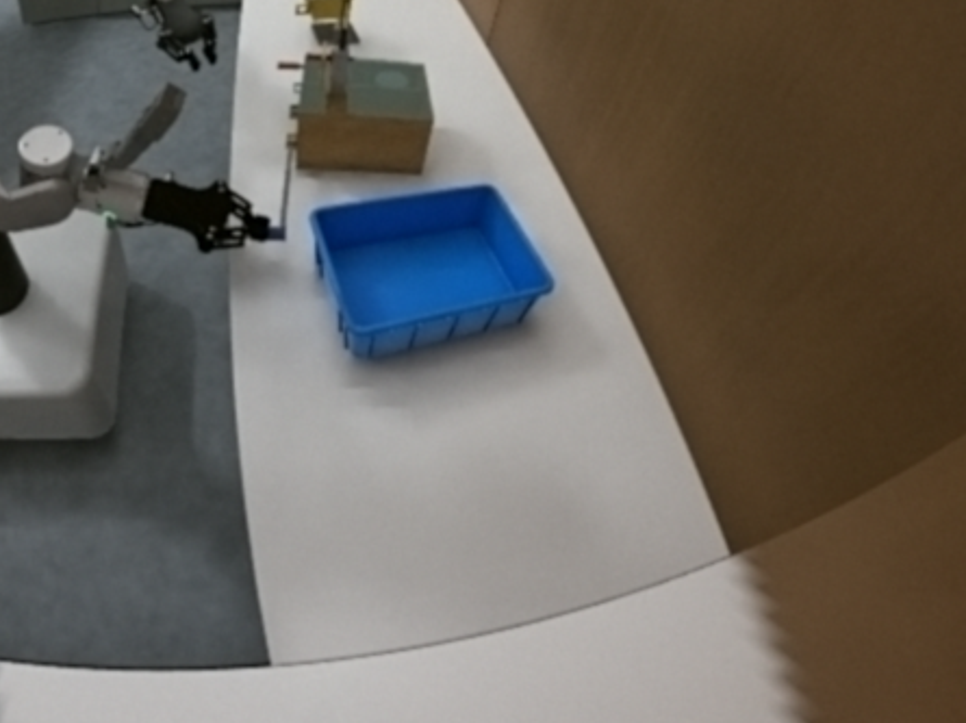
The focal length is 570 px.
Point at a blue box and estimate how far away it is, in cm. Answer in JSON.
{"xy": [463, 246], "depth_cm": 72.3}
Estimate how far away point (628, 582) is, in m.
0.503
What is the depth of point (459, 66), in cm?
101.3
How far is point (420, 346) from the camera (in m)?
0.622
